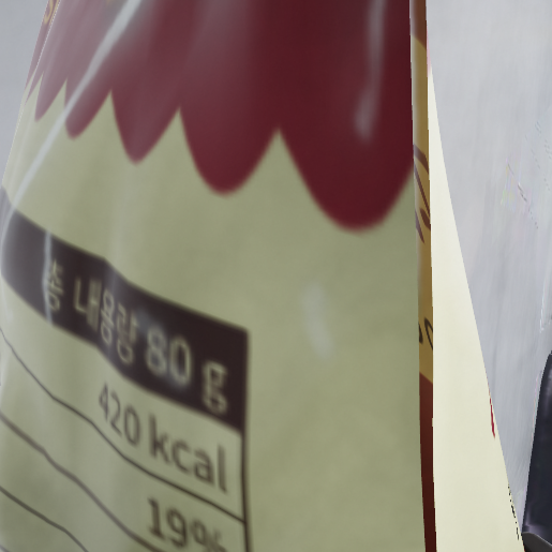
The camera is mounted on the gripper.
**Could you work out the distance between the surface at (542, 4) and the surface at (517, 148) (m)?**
0.20 meters.

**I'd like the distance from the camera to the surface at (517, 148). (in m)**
1.21 meters.

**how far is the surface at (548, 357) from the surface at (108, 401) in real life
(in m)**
1.92 meters.

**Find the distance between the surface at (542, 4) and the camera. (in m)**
1.21 meters.

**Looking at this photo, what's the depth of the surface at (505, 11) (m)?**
1.01 meters.

